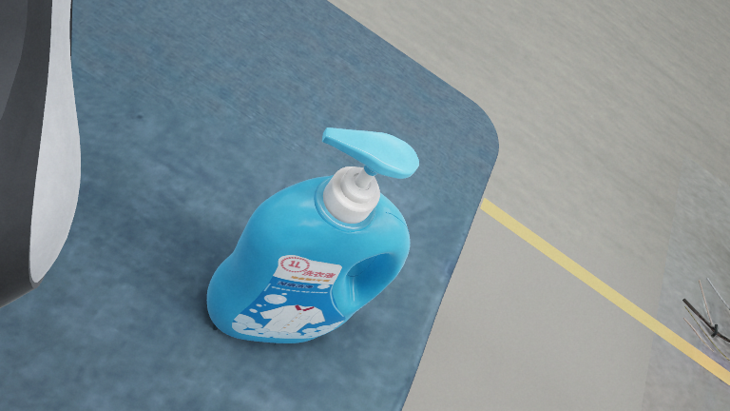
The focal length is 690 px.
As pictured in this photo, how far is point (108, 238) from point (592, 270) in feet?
5.087

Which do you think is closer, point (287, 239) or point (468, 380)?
point (287, 239)

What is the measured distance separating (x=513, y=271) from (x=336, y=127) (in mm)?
1111

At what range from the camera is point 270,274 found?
0.514 meters

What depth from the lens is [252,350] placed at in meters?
0.632

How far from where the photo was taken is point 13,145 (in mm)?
206

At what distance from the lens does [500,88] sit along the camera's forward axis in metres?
2.112

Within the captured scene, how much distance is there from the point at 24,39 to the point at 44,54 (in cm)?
1.1

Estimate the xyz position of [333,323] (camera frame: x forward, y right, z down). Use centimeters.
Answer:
(61.1, -2.8, 10.4)

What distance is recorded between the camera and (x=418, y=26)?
2094 millimetres

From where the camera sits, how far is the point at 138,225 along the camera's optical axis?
2.113 feet

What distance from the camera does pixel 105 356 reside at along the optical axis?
1.897ft

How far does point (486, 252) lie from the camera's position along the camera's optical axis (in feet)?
5.854

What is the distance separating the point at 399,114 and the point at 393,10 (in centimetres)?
132.0

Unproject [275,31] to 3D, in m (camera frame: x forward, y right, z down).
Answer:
(0.827, -0.107, -0.207)

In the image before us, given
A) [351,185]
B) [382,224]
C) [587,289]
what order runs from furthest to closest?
1. [587,289]
2. [382,224]
3. [351,185]

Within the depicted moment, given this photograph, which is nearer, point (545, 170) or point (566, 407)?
point (566, 407)
